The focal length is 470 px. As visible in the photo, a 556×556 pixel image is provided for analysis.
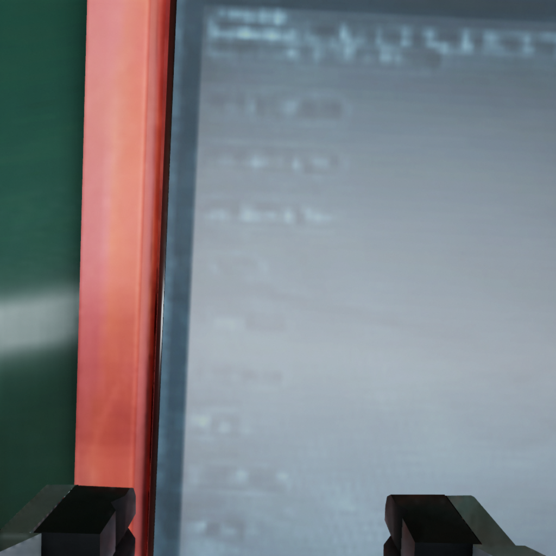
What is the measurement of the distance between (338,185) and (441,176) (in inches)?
1.29

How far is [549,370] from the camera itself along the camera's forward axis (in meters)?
0.153

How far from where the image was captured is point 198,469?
155 mm

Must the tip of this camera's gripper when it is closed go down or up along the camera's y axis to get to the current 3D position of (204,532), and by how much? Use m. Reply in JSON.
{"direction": "down", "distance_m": 0.038}

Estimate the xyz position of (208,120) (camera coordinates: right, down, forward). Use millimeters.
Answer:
(-22, -50, 151)

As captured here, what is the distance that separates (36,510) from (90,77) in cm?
12.0

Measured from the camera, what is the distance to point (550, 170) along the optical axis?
0.496 ft

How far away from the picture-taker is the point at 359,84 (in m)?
0.150

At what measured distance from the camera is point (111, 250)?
144mm

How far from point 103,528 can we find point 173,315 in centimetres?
8.8

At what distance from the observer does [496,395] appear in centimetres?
15.4

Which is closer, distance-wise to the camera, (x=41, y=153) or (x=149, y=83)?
(x=149, y=83)

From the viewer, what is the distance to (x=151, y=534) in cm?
15.5

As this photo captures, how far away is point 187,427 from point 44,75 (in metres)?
0.132

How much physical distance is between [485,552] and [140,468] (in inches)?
4.63

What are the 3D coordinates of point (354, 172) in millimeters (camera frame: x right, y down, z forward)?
(24, -34, 151)

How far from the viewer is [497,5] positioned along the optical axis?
5.88 inches

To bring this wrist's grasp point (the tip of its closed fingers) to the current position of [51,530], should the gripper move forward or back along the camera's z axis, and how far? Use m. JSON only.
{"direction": "back", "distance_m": 0.019}

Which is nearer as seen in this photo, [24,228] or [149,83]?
[149,83]

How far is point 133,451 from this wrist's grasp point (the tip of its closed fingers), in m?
0.074

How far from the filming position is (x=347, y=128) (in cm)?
15.1

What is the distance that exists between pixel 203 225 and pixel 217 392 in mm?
54

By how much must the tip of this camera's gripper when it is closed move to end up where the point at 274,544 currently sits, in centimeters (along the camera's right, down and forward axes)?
(0.2, 4.3, 6.9)

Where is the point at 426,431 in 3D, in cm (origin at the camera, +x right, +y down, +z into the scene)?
(4.8, 5.0, 15.4)
